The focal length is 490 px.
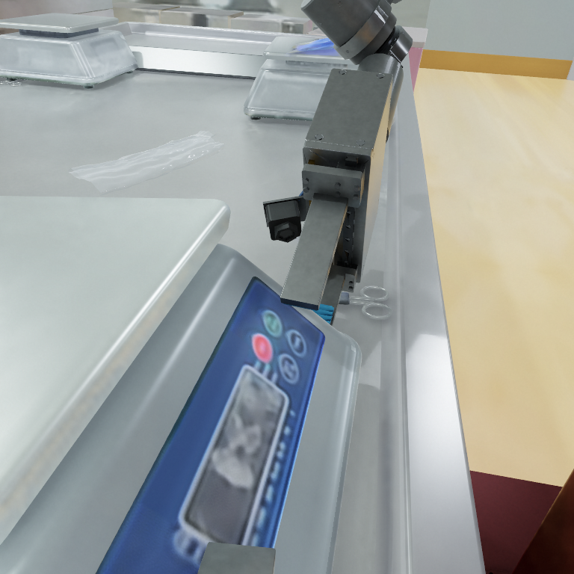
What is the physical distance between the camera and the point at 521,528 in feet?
2.451

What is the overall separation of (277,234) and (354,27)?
0.214 metres

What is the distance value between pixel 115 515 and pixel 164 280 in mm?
95

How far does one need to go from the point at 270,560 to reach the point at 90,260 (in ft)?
0.500

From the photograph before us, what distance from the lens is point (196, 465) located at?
0.195m

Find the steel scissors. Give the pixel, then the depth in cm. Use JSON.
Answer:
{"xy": [342, 300], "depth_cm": 45.3}

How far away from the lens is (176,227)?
259mm

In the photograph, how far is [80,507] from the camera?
15.9 cm

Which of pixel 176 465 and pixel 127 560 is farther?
pixel 176 465

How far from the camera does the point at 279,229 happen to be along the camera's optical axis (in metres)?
0.356

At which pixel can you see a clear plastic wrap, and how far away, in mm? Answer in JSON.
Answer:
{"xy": [204, 146], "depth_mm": 776}

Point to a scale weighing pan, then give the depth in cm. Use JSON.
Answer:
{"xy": [63, 24], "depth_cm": 106.3}

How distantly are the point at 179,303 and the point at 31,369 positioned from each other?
0.093 meters

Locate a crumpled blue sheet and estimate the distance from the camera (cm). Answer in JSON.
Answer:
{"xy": [321, 45], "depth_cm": 90.4}

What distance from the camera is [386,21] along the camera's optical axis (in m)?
0.432

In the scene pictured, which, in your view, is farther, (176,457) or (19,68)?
(19,68)

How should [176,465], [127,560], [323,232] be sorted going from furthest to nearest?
[323,232]
[176,465]
[127,560]

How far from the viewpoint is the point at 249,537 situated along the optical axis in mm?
192

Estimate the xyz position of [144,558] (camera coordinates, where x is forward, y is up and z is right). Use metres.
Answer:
(0.162, -0.090, -0.047)

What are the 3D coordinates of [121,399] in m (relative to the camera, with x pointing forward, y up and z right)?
(0.196, -0.045, -0.066)

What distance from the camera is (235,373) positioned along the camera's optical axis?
0.781 ft
